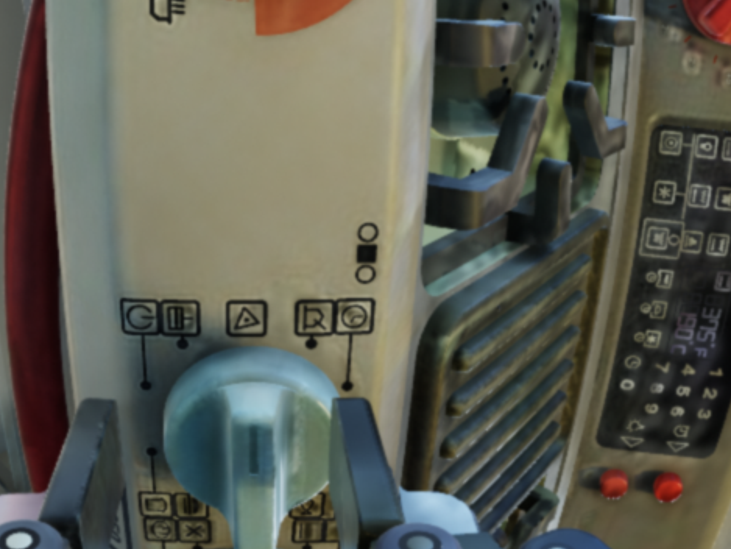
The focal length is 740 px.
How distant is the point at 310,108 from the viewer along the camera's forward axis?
0.140m

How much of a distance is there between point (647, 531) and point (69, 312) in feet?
1.038

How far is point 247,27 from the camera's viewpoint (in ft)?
0.434

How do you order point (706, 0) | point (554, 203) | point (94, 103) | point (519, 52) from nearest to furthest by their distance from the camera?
point (94, 103) → point (519, 52) → point (554, 203) → point (706, 0)

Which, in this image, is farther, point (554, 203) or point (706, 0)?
point (706, 0)

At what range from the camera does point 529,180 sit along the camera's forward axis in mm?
259

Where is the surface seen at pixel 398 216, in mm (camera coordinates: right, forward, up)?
(7, 153, 12)

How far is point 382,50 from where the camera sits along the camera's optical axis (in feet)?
0.453

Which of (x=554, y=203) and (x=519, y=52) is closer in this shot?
(x=519, y=52)

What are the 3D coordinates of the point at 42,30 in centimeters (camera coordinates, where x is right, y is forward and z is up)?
(-8.3, 17.0, 6.2)

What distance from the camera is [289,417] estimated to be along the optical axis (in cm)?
15.2

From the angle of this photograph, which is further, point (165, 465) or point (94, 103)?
point (165, 465)

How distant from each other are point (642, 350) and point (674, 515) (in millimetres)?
99

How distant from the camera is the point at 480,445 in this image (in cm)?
22.0

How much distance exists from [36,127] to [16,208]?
0.075 ft

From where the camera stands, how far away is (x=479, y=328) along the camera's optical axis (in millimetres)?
197

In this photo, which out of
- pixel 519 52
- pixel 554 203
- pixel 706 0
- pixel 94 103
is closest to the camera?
pixel 94 103

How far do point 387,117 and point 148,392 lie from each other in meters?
0.080

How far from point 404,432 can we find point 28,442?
11.3 centimetres

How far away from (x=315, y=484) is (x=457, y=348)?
2.03 inches

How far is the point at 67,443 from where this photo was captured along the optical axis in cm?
11.5

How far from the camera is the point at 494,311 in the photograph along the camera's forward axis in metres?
0.202

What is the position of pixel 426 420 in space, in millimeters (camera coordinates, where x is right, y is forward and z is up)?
(15, 181, -36)
